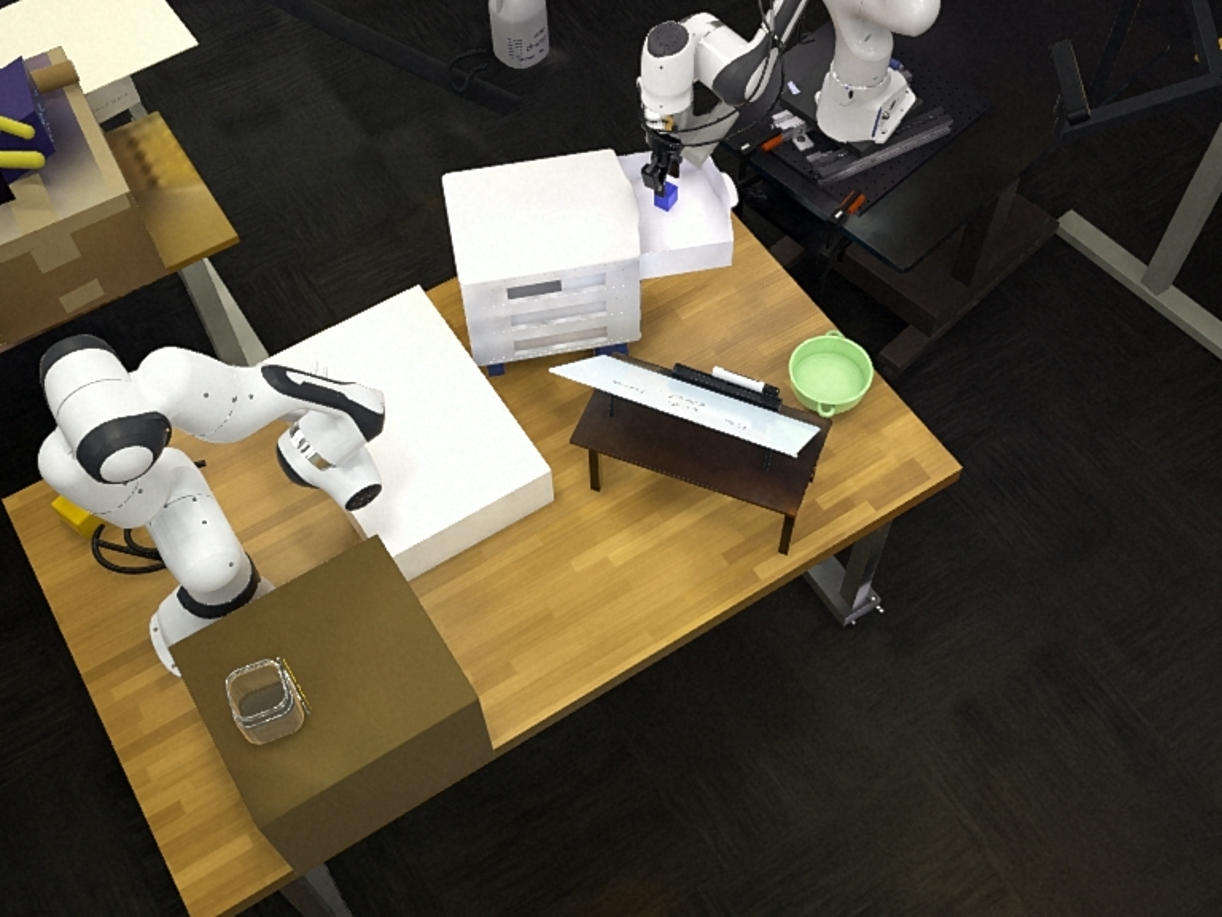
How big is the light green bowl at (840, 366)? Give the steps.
True size ≈ 15.7 cm
Edges: (800, 344), (858, 402)
Size in pixels = √((858 - 800)² + (402 - 344)²) = 82 px
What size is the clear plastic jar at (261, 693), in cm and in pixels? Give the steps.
True size ≈ 11.6 cm
Edges: (250, 665), (278, 738)
Size in pixels = √((278 - 250)² + (738 - 665)²) = 78 px
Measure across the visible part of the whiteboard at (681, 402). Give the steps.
True size ≈ 40.8 cm
Edges: (569, 363), (804, 445)
Size in pixels = √((804 - 569)² + (445 - 363)²) = 249 px
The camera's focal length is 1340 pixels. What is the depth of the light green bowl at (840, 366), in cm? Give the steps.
Distance = focal length · true size / size in pixels = 1340 · 15.7 / 82 = 256.6 cm
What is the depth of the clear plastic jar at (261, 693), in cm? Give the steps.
Distance = focal length · true size / size in pixels = 1340 · 11.6 / 78 = 199.3 cm
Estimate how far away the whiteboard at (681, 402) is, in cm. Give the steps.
Distance = focal length · true size / size in pixels = 1340 · 40.8 / 249 = 219.6 cm
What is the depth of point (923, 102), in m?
2.939
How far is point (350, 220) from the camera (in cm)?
376.7
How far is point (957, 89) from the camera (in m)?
2.958
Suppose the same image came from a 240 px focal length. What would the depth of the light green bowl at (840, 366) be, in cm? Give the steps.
Distance = focal length · true size / size in pixels = 240 · 15.7 / 82 = 46.0 cm
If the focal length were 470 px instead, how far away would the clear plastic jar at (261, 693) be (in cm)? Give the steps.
Distance = focal length · true size / size in pixels = 470 · 11.6 / 78 = 69.9 cm
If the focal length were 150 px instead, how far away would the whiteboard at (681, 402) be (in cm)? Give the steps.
Distance = focal length · true size / size in pixels = 150 · 40.8 / 249 = 24.6 cm
